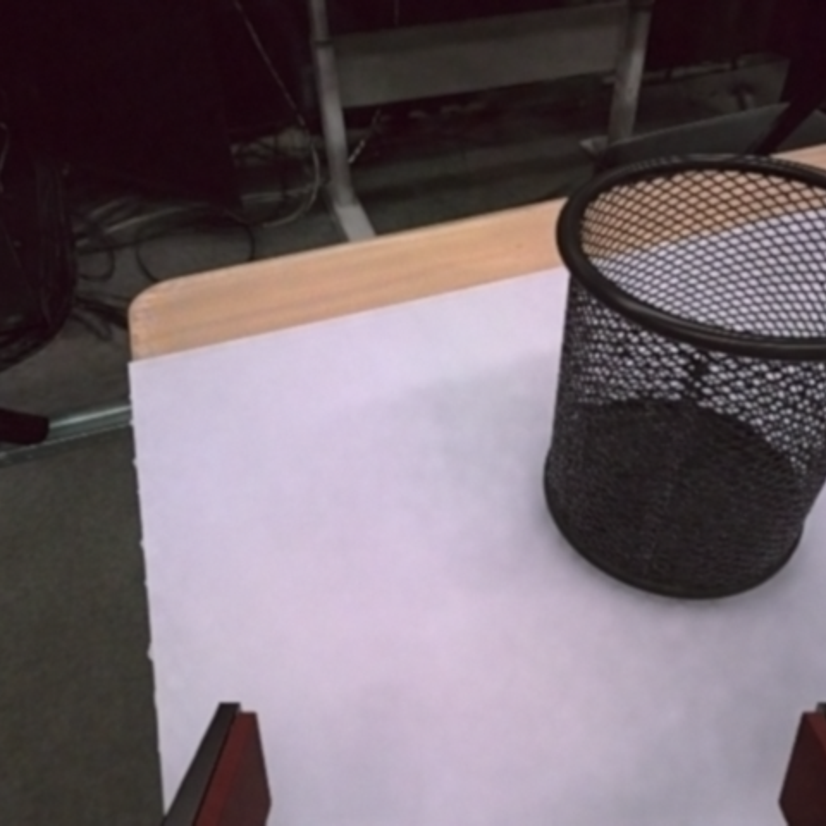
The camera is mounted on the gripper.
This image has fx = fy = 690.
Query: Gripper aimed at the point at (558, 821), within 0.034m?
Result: no
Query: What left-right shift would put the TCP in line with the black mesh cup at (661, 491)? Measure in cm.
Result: Close to 4.0cm to the right.
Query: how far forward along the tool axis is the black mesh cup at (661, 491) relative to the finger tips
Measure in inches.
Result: 2.7in in the pointing direction.
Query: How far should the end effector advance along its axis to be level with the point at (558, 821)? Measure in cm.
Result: 2.4cm or so.
